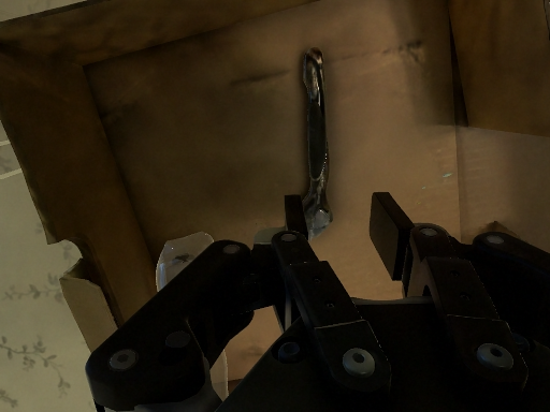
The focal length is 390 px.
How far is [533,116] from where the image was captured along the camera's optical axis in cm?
19.5

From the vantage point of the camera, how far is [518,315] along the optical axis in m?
0.122

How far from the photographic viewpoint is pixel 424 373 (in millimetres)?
78

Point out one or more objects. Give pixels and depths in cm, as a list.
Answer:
- razor [317, 101]: 25.4 cm

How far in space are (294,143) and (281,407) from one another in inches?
8.65

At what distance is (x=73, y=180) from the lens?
0.709ft

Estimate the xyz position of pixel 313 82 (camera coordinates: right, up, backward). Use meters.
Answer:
(0.025, 0.080, -0.251)

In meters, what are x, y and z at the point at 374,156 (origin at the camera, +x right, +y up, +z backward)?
(0.071, 0.036, -0.278)

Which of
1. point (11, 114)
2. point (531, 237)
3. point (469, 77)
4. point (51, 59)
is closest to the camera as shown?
point (11, 114)

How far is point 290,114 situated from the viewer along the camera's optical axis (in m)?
0.269

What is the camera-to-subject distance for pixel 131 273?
261 mm

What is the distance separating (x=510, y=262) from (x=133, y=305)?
219 millimetres

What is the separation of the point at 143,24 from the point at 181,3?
31mm

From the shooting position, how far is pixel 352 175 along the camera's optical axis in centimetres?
28.2

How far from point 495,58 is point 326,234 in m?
0.156

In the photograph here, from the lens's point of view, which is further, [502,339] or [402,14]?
[402,14]

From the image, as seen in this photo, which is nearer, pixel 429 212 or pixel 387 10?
pixel 387 10

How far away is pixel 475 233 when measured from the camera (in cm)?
29.6
